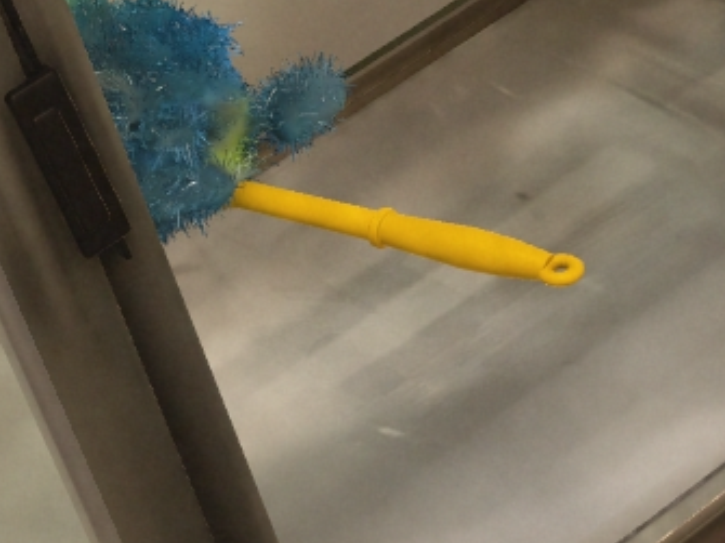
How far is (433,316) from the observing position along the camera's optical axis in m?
1.592

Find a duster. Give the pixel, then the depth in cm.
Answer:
(185, 133), 109.0 cm

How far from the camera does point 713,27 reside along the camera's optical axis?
178.2 centimetres

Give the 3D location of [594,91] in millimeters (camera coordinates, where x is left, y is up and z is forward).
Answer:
(-167, 130, 1755)

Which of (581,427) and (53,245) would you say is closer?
(53,245)

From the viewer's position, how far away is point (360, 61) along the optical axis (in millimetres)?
1171

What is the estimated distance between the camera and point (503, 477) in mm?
1449

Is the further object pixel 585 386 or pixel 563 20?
pixel 563 20

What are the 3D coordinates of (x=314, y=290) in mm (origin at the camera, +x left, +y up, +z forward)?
(33, -13, 1649)

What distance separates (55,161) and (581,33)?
2.835 feet

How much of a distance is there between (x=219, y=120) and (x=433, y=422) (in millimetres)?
445

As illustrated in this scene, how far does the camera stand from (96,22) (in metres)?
1.097

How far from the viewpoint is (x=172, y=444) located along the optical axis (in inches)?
44.41

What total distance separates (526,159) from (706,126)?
12.6 cm

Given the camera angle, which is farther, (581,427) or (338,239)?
(338,239)

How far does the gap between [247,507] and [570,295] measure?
45.0 cm

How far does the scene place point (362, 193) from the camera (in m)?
1.729

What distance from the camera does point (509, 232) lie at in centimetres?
164.5
